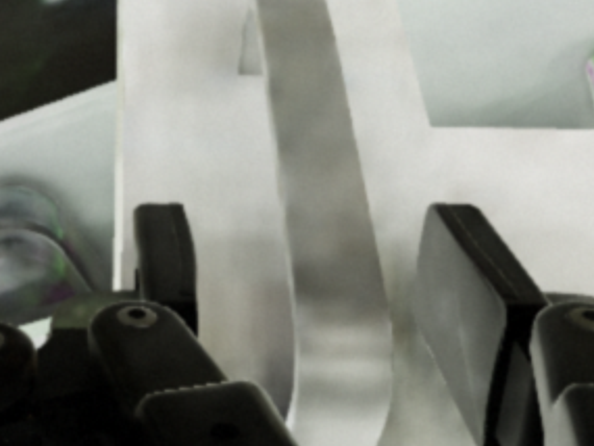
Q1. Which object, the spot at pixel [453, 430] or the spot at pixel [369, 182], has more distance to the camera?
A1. The spot at pixel [369, 182]

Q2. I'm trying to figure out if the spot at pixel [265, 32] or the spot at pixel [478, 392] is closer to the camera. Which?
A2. The spot at pixel [478, 392]

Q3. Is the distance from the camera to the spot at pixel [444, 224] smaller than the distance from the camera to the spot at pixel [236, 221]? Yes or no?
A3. Yes

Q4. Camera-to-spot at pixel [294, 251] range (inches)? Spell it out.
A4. Six inches

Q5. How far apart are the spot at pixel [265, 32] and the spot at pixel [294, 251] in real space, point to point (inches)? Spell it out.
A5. Two inches

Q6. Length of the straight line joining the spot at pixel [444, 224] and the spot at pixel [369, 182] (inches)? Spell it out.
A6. Two inches

